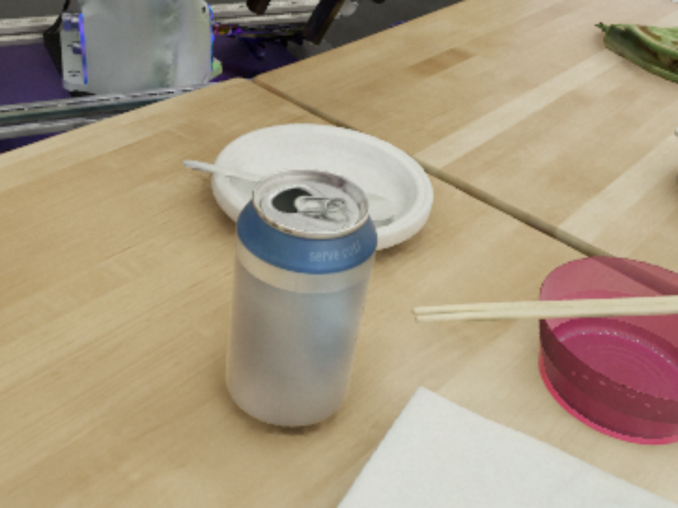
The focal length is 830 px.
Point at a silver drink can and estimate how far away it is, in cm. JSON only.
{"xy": [277, 249], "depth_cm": 36.0}
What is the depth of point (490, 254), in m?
0.573
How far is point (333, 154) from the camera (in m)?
0.634
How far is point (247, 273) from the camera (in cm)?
37.5
